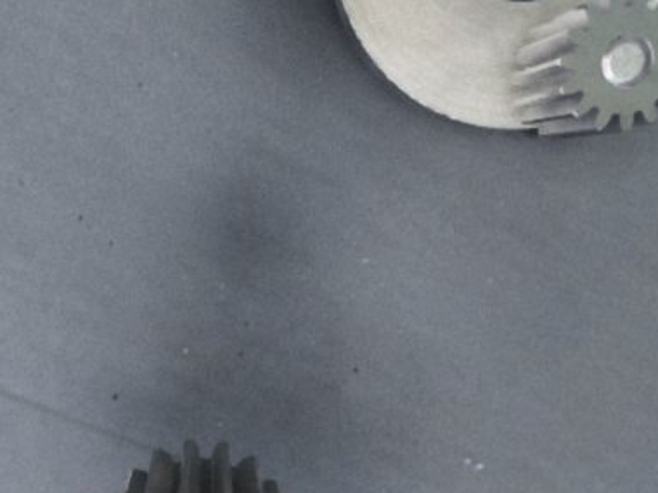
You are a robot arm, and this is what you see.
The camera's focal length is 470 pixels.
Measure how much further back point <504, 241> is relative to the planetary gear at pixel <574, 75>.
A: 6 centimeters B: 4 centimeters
B
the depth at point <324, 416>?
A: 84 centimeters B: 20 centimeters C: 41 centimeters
B
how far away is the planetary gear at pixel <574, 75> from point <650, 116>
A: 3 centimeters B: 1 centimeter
A
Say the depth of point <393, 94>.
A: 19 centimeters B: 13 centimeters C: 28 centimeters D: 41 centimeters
A
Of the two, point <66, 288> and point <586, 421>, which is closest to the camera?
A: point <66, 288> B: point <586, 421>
A
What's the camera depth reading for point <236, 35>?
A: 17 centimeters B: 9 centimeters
A
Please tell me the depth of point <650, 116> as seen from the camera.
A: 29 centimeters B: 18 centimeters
B
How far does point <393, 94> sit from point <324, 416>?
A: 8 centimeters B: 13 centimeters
B
